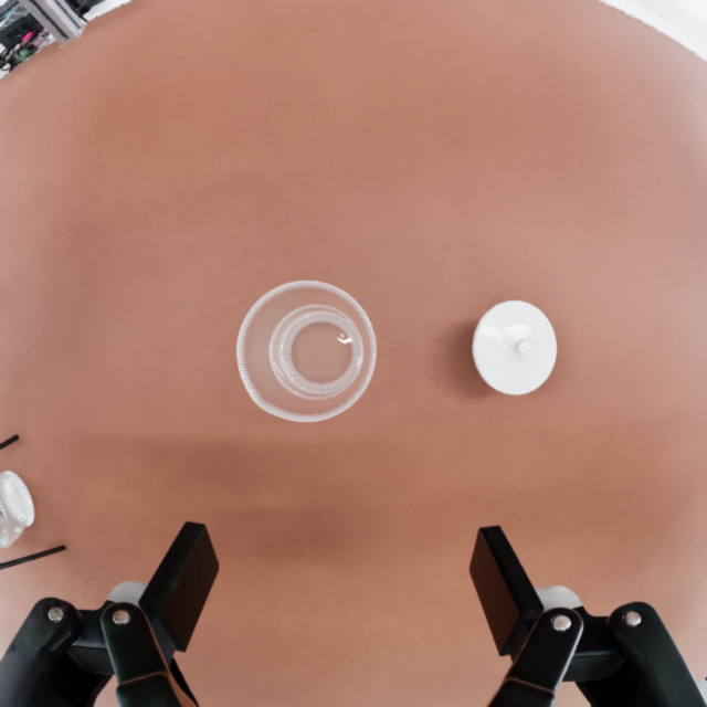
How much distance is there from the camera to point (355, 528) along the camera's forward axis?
0.697 ft

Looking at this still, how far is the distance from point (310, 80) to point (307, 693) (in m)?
0.529

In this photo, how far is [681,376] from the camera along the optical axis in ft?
0.692

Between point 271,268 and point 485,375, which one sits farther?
point 271,268

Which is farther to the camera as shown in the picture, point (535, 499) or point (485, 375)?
point (535, 499)

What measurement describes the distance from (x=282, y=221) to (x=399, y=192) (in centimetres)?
8.0

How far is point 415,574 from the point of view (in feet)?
0.695

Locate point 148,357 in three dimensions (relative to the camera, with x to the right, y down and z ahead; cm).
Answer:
(-14.3, 0.3, 21.4)

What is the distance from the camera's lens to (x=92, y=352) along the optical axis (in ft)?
0.705

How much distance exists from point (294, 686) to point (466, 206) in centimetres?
42.3

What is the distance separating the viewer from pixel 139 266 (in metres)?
0.215

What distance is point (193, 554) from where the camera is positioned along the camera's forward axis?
8.5 centimetres

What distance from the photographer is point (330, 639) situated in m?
0.212

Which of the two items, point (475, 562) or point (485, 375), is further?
point (485, 375)

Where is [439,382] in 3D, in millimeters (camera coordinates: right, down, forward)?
(53, 18, 213)

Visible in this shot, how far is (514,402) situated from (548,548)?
0.414 ft

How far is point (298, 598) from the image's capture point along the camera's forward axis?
212mm
